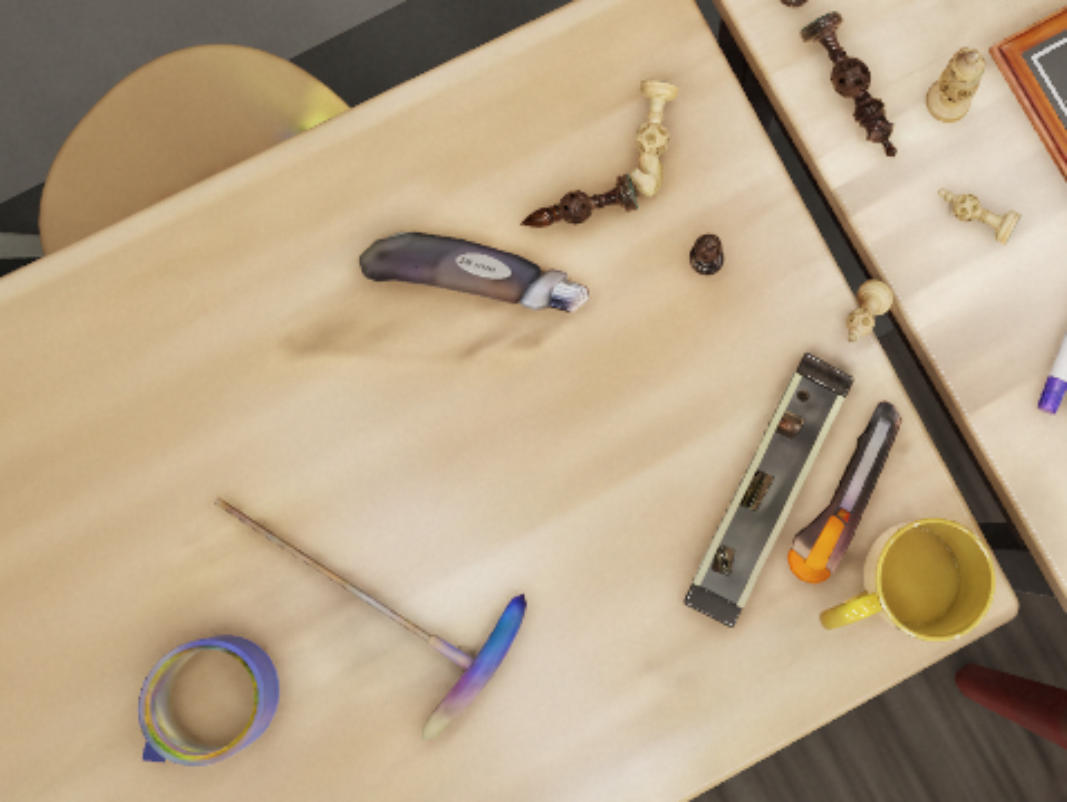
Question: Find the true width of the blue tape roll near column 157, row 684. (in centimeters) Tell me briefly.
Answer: It's about 9.7 cm across.

